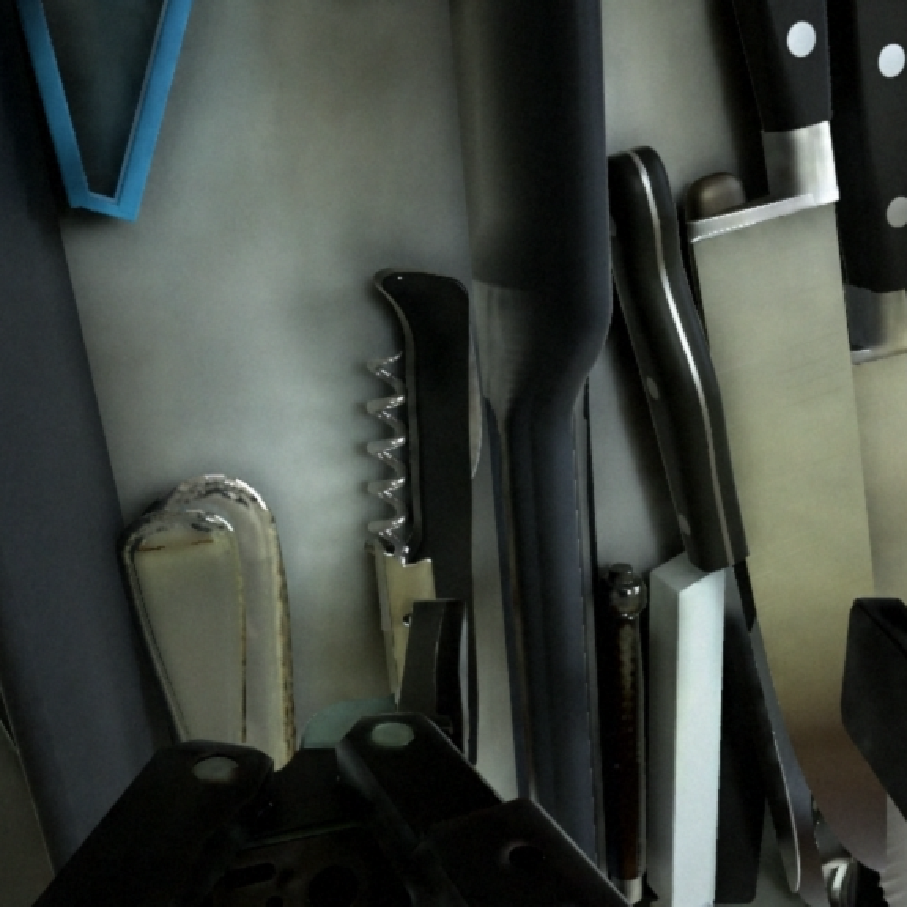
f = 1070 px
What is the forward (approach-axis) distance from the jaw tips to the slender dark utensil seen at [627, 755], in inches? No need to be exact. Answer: I'd say 4 in.
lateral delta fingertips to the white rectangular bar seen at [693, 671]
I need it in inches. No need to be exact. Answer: 1 in right, approximately.
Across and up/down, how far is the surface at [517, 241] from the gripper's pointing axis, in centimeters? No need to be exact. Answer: The in-plane displacement from the gripper axis to the surface at [517, 241] amounts to 2 cm left and 6 cm up.
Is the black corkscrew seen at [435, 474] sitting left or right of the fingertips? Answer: Left!
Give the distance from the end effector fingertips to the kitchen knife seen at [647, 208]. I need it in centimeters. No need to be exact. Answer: Around 10 cm to the kitchen knife seen at [647, 208].
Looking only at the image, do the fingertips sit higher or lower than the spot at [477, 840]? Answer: In the image, the fingertips appear higher than the spot at [477, 840].
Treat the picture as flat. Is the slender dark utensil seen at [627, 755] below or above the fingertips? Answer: The slender dark utensil seen at [627, 755] appears below the fingertips in the picture.
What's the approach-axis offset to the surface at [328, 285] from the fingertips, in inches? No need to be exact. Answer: About 3 in, forward only.
